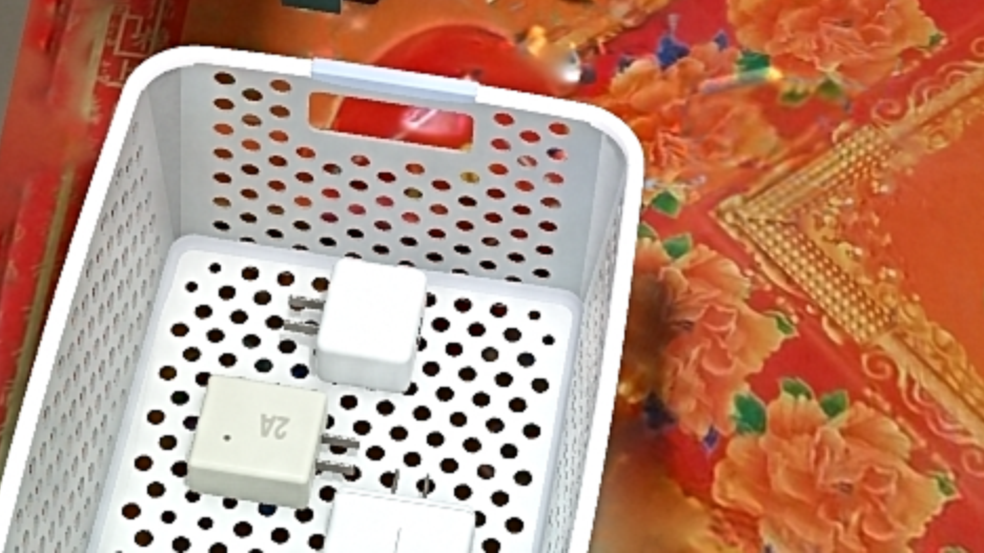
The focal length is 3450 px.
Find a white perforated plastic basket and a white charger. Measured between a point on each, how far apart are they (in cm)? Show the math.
White perforated plastic basket: pixel (167, 93), depth ≈ 140.7 cm
White charger: pixel (356, 312), depth ≈ 142.0 cm
Gap across the image ≈ 11.8 cm
Depth gap = 142.0 - 140.7 = 1.3 cm
Distance = √(gap across the image² + depth gap²) = √(11.8² + 1.3²) = 11.9 cm
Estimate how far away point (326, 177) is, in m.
1.434
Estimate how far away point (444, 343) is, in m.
1.448
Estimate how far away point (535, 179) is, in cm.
141.8
